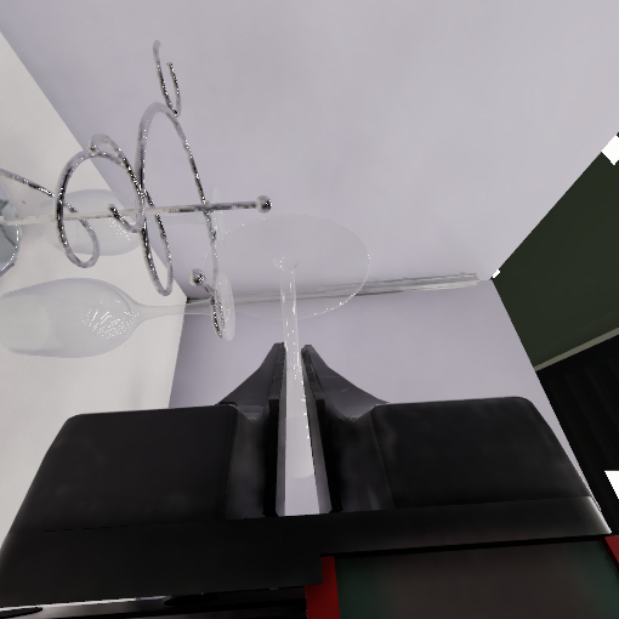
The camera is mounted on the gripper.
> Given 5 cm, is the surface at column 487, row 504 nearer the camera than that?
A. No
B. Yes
B
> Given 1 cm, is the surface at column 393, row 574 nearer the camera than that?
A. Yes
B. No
B
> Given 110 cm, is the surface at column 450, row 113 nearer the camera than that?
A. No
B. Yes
B
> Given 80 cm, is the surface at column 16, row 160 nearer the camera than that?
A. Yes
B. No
A
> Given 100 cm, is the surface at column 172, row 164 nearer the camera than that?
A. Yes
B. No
A
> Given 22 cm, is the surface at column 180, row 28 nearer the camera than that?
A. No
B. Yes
A
